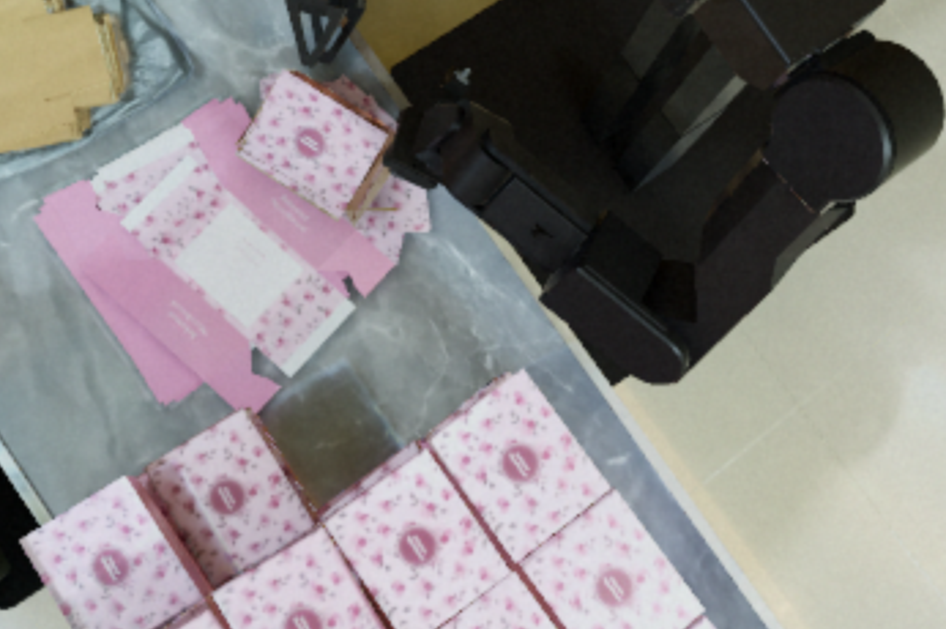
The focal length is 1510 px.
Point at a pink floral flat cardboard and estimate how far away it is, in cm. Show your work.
Pixel: (231, 299)
Edges: (181, 161), (346, 317)
Size in pixels = √((346 - 181)² + (317 - 161)²) = 227 px
Actual size ≈ 27.0 cm
Distance = focal length × actual size / size in pixels = 1510 × 27.0 / 227 = 179.6 cm
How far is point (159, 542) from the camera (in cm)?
144.5
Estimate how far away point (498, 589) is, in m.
1.411
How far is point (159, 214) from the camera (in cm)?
177.6
